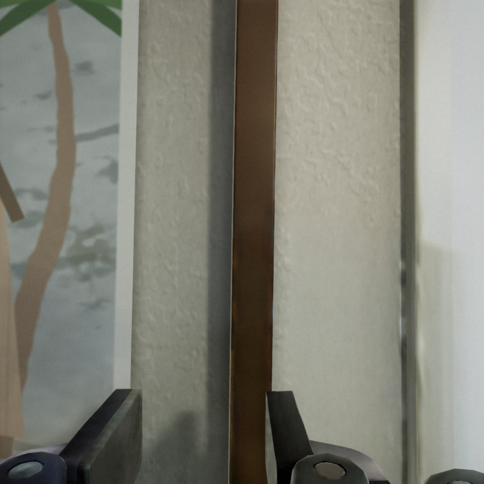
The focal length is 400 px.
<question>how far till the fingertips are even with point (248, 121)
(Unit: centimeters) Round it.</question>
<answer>5 centimeters.</answer>
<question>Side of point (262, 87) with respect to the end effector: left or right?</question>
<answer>Right.</answer>
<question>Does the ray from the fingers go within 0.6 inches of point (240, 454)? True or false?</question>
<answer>False.</answer>
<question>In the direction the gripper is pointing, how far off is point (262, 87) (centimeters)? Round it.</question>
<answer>5 centimeters.</answer>
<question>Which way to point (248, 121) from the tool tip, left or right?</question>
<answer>Right.</answer>
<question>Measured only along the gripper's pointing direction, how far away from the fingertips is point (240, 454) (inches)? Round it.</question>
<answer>2 inches.</answer>
